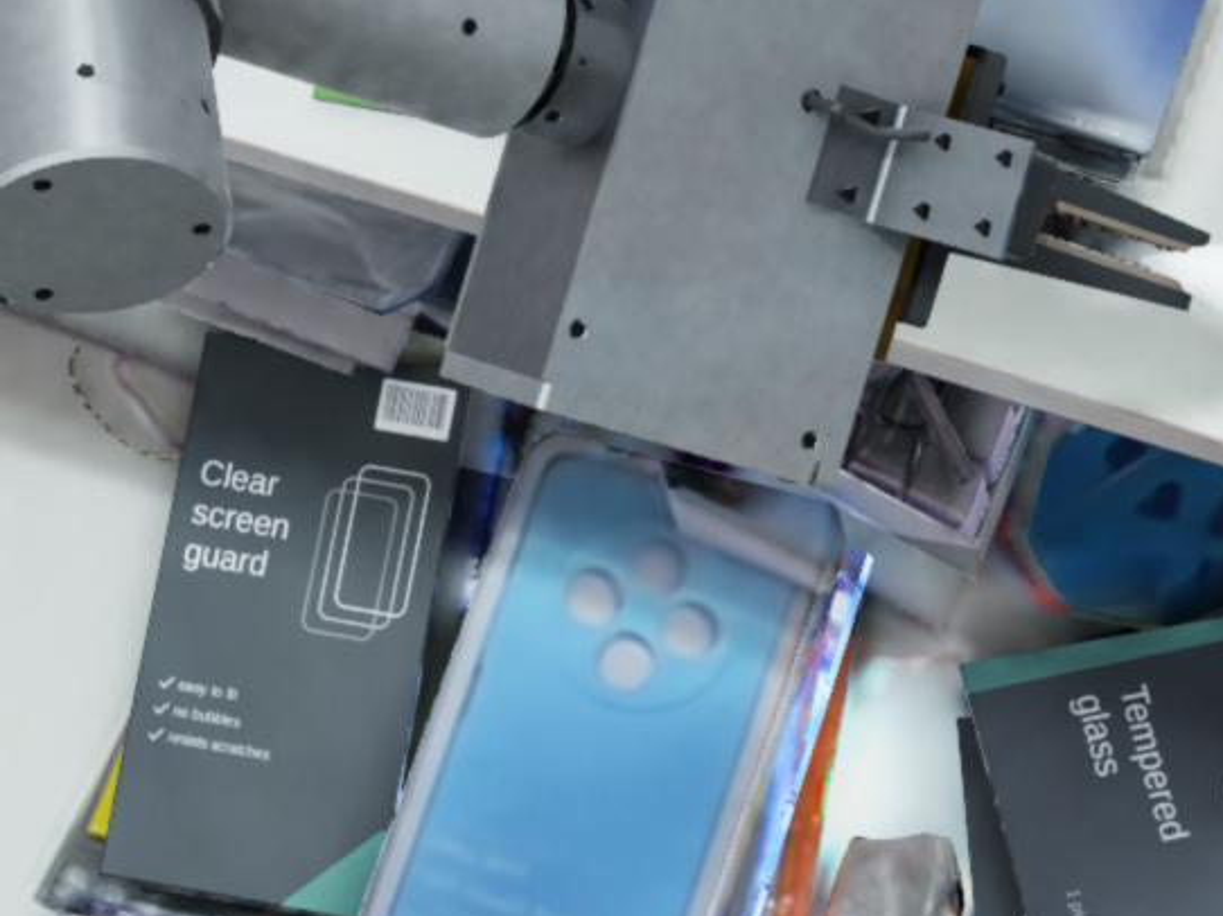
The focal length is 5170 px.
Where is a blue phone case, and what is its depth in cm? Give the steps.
Location: (612, 571)
Edge pixels: (429, 719), (751, 828)
Apparent size = √((751 − 429)² + (828 − 719)²) = 340 px
Real size ≈ 10.3 cm
Distance = focal length × real size / apparent size = 5170 × 10.3 / 340 = 156.6 cm
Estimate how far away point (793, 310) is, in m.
1.148
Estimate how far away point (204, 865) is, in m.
1.567
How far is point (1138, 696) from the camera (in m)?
1.536
